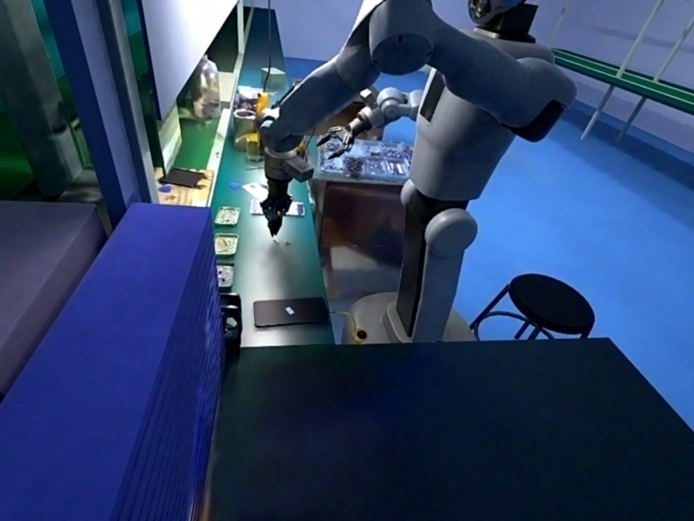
Query: The bottle near (207, 76) is further than the black rectangular slab near (277, 317) by how much? Roughly is fine.
Result: About 0.78 m
Query: Report the depth value at the spot at (413, 404). Roughly is fine.
Result: About 0.69 m
Query: For the log: distance between the spot at (413, 404) and the stool near (547, 307)? Roughly is fine.
Result: About 0.99 m
Query: Measure the straight-line distance from the black rectangular slab near (277, 317) to the bottle near (207, 76). Roughly is fine.
Result: About 1.30 m
Query: What is the distance between the camera and the stool near (547, 307)? Roughly is fine.
Result: About 1.44 m
